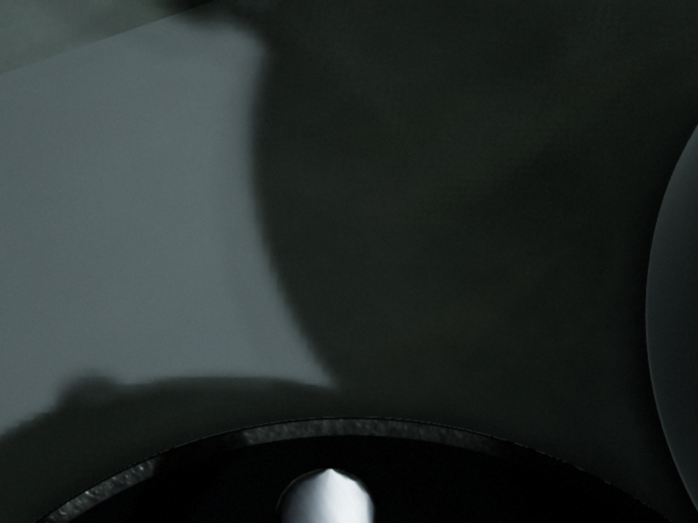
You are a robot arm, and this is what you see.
farther from lens, the point at [432, 331] or the point at [159, 500] = The point at [432, 331].
the point at [490, 395] / the point at [277, 226] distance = 6.5 cm.
the point at [370, 406] camera depth = 22.6 cm.
distance the point at [243, 406] to the point at [159, 500] = 3.8 cm.
estimated depth of the point at [490, 395] = 22.8 cm.
the point at [631, 68] distance from lens = 25.5 cm.
